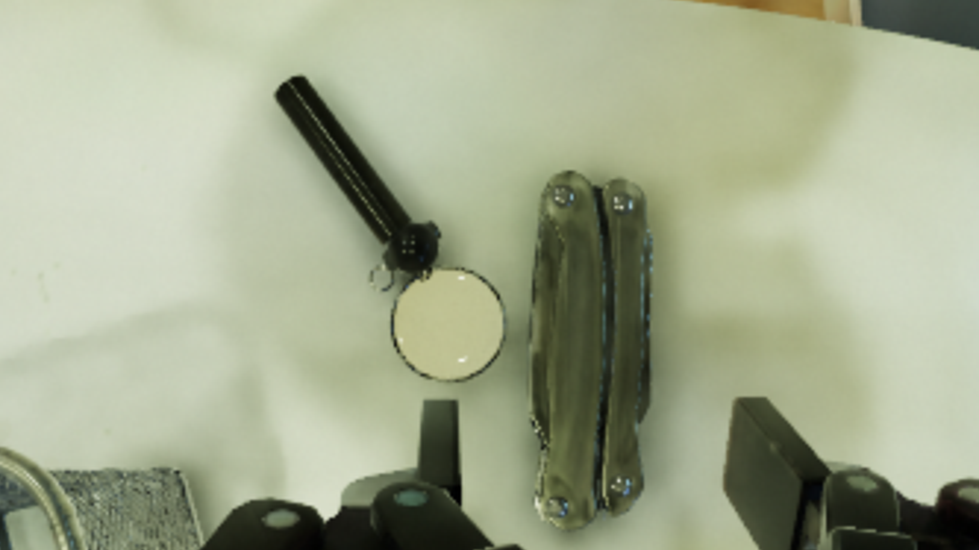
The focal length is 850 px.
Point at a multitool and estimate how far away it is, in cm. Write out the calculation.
Pixel: (598, 330)
Edges: (575, 170), (598, 543)
Apparent size = sqrt((598 - 575)^2 + (543 - 170)^2) = 374 px
Physical size ≈ 10.3 cm
Distance from the camera = focal length * physical size / apparent size = 850 * 10.3 / 374 = 23.4 cm
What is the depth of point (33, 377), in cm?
23.7
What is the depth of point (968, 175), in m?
0.257
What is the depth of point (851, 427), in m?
0.251
